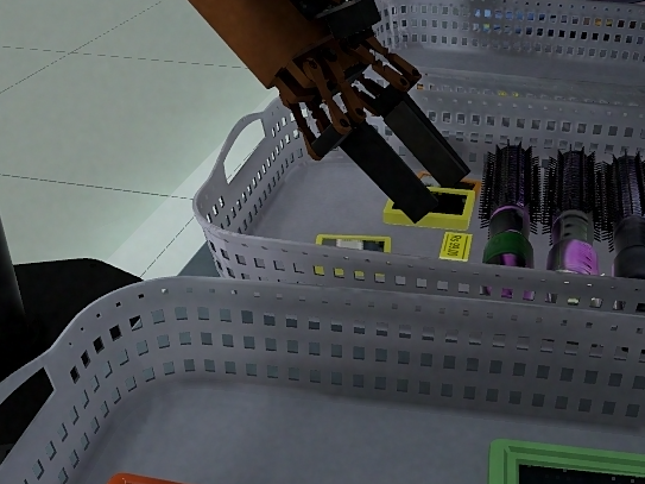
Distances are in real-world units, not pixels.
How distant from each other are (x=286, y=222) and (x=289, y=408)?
20.9 centimetres

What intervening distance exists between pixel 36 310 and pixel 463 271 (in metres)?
1.076

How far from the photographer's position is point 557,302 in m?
0.459

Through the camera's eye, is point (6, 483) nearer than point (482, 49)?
Yes

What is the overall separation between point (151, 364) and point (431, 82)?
396mm

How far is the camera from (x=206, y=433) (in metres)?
0.442

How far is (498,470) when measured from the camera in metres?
0.394

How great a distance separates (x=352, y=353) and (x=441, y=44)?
61.4cm

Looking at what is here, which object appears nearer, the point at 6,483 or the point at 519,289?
the point at 6,483

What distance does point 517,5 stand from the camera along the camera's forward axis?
931mm

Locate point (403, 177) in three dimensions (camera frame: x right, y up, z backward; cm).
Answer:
(4.9, 3.8, -49.7)

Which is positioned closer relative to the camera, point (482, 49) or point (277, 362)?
point (277, 362)

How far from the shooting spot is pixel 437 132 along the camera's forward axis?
0.537 m

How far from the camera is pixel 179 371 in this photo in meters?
0.465

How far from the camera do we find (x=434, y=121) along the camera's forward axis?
27.15 inches

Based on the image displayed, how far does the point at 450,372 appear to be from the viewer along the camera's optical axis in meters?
0.437

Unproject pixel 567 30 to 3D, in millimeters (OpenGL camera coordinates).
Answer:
(274, 237, -922)
